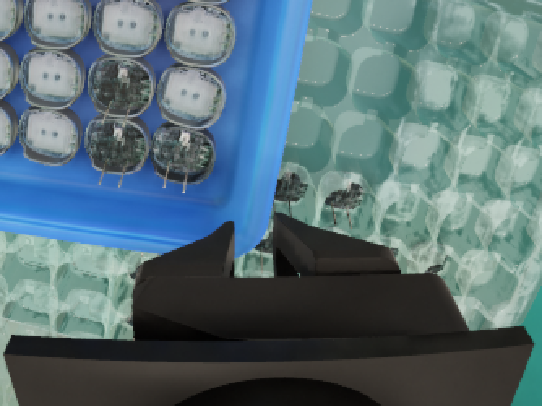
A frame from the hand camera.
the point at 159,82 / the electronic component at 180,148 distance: 30 mm
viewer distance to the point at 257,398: 101 mm
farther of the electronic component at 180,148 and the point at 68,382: the electronic component at 180,148
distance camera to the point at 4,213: 240 mm
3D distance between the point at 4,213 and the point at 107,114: 65 mm
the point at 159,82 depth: 235 mm
